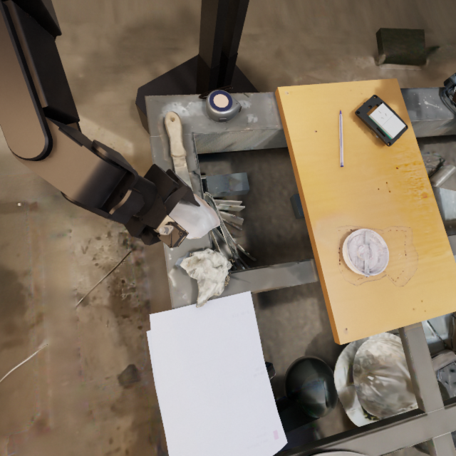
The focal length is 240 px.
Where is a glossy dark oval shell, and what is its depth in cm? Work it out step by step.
Position in the image: (304, 380)
Endpoints: (298, 403), (329, 367)
Apparent span = √((329 − 298)² + (403 − 367)²) = 48 px
True span ≈ 14.5 cm
Depth = focal length × true span ÷ apparent span = 240 × 14.5 ÷ 48 = 72.5 cm
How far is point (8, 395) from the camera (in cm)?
116.2
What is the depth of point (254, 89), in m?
1.387
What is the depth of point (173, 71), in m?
1.323
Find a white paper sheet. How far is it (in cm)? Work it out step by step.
Position in the image: (229, 415)
Endpoints: (158, 397), (267, 371)
Apparent span = √((267 − 158)² + (397 − 371)²) = 112 px
True span ≈ 20.9 cm
Depth = focal length × true span ÷ apparent span = 240 × 20.9 ÷ 112 = 44.8 cm
